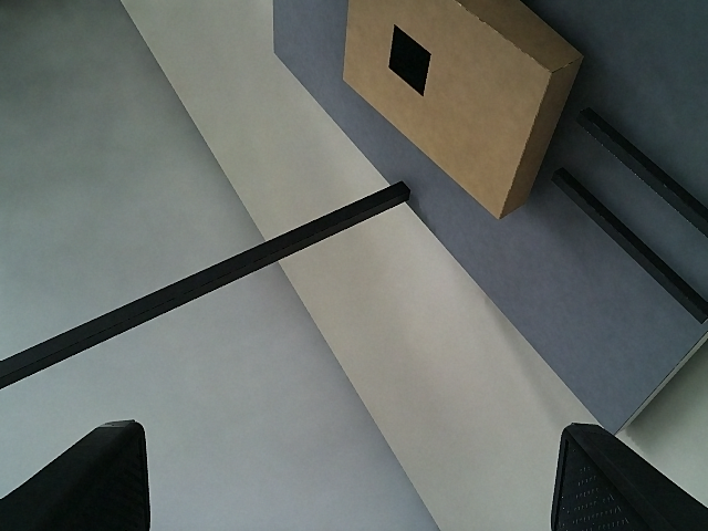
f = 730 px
1. How far am I from the point at <493, 43>, measured at the fingertips? Give it in m.
Approx. 0.167 m.
2. Distance the end effector must still advance to come level with the point at <686, 138>? Give it in m.
Approx. 0.115 m.
3. What's the depth of the point at <410, 103> in this frame? Give it in m.
Approx. 0.294 m.
4. how far sideways is the point at <410, 103> from the tool tip
Give it in m.
Right by 0.025 m.
5. Which way in the onboard image, up or down, gets the tool pointing at the point at <410, 103>?
Up.
6. How should I move — left/right, up/down — so the gripper aims at the point at <686, 138>? Give it in m.
Right by 0.101 m, then up by 0.035 m.
